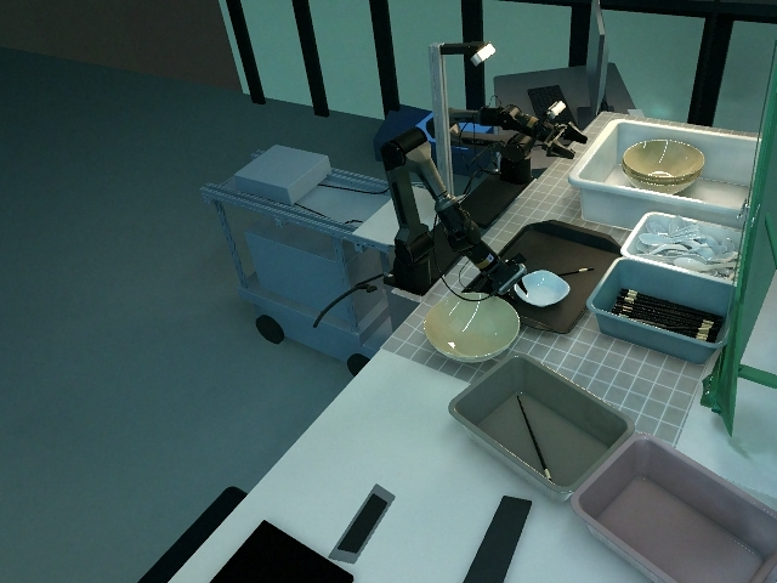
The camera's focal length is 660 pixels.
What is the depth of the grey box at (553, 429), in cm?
133.3
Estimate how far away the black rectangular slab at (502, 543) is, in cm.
116.5
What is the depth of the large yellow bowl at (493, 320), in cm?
152.8
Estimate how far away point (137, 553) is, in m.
2.122
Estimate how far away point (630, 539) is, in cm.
117.4
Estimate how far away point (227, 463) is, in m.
2.355
